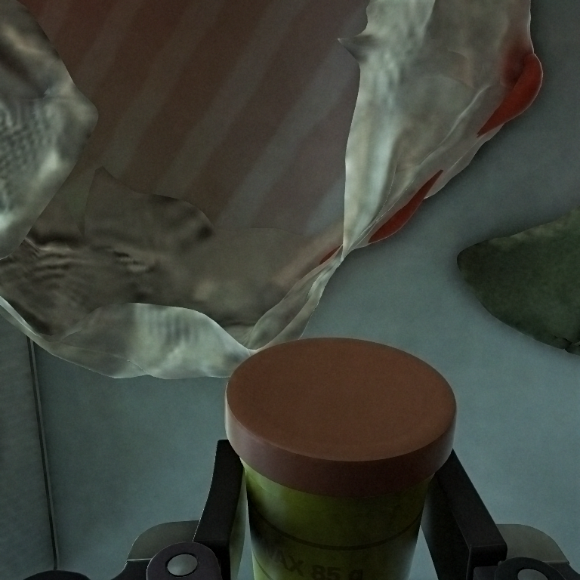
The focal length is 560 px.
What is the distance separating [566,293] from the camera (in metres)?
0.243

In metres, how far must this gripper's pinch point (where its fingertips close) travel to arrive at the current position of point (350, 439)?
0.041

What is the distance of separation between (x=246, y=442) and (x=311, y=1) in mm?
249

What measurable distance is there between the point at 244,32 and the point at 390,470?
0.262 meters

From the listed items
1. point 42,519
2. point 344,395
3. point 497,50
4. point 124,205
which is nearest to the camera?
point 344,395

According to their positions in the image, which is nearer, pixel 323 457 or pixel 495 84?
pixel 323 457

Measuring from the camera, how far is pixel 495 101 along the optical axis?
234 millimetres

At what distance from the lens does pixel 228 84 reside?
303 mm

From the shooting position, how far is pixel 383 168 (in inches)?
9.08

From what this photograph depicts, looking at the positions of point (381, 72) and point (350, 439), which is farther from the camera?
point (381, 72)

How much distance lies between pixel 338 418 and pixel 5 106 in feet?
0.769

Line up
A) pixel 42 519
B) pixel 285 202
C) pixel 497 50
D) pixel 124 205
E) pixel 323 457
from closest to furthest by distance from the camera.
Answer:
pixel 323 457, pixel 497 50, pixel 285 202, pixel 124 205, pixel 42 519

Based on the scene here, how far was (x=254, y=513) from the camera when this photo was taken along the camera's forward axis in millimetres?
122

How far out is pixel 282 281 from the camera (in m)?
0.294

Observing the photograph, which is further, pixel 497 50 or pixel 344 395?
pixel 497 50

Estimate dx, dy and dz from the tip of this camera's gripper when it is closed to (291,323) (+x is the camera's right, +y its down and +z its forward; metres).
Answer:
(-0.010, -0.033, 0.087)

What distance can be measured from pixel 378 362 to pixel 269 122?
19.9cm

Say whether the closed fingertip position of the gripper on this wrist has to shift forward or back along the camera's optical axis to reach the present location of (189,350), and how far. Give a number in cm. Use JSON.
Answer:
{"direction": "forward", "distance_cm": 10.7}

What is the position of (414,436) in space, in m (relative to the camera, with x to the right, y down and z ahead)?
(0.023, 0.028, 0.105)

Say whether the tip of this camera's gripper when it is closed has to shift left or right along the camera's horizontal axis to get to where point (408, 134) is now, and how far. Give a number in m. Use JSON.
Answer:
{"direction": "right", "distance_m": 0.039}

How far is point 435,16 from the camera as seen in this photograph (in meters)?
0.220

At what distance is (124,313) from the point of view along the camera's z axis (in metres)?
0.257

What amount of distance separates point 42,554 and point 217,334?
0.821 feet

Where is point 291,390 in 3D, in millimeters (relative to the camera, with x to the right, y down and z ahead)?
(0, 22, 122)

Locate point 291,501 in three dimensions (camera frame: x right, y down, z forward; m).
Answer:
(0.000, 0.041, 0.109)

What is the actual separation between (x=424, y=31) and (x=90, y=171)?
8.19 inches

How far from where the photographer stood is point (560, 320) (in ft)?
0.826
